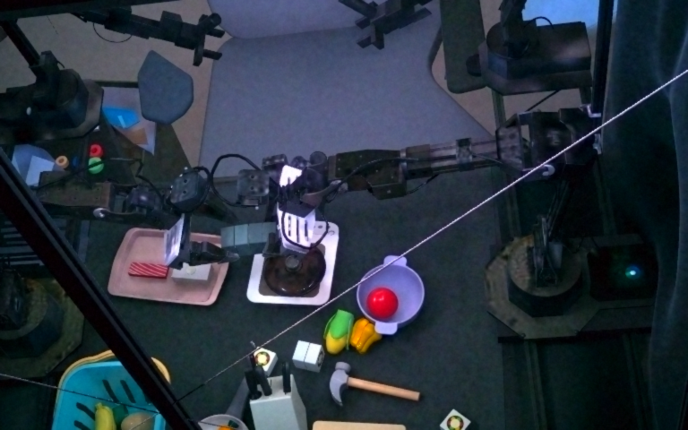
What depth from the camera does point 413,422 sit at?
179.5 cm

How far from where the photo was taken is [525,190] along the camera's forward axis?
79.11 inches

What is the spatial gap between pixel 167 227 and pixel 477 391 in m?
0.599

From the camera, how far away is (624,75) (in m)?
1.664

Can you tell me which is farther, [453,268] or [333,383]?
[453,268]

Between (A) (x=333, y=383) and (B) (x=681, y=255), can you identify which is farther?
(A) (x=333, y=383)

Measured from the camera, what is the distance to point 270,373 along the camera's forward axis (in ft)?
6.174

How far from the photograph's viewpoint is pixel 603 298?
1.810 metres

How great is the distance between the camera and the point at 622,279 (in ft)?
5.859

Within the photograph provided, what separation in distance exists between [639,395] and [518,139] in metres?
0.537

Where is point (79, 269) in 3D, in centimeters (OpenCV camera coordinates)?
(-23.0, 4.7, 92.3)

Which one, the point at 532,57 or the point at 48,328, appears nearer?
the point at 48,328

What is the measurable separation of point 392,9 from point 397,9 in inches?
0.46

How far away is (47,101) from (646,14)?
1.207 m

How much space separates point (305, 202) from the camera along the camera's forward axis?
5.163 ft

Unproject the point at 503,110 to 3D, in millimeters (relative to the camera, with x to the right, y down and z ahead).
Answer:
(313, -206, 2091)

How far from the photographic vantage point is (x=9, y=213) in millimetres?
819
